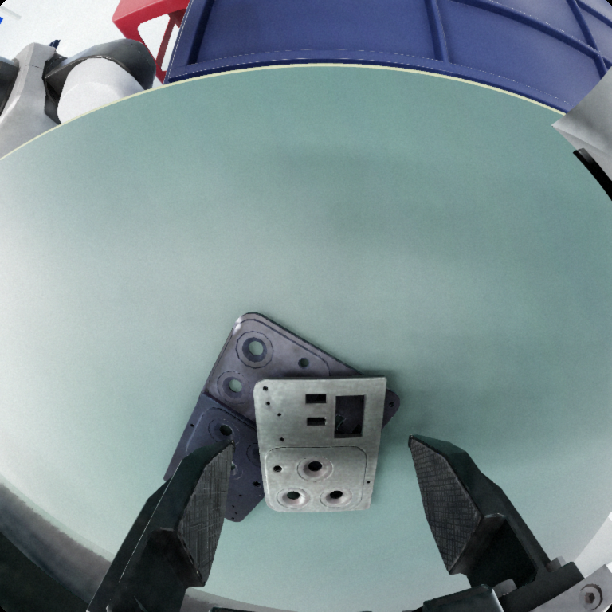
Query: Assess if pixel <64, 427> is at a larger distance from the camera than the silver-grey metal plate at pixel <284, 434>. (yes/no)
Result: yes
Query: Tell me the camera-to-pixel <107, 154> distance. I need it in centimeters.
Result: 11.3
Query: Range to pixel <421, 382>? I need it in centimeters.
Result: 11.2
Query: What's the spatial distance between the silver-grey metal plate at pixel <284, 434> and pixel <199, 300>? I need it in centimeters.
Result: 6.5
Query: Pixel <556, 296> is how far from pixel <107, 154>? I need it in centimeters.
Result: 22.6
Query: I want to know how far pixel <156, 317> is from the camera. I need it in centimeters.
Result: 12.1
